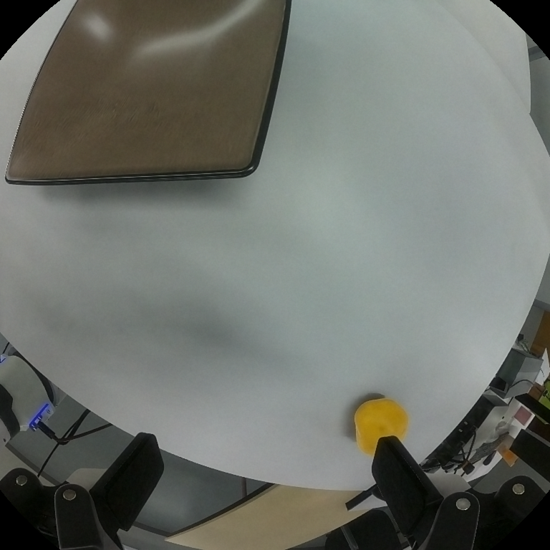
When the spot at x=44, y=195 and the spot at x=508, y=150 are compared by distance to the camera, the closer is the spot at x=44, y=195.
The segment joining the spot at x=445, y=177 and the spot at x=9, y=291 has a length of 52.4 centimetres.
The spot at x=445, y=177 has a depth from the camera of 19.9 centimetres.
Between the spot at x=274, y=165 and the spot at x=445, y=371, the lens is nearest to the spot at x=274, y=165.
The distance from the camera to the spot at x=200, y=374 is 21.1 centimetres.
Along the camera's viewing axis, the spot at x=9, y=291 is 16.3 centimetres out.
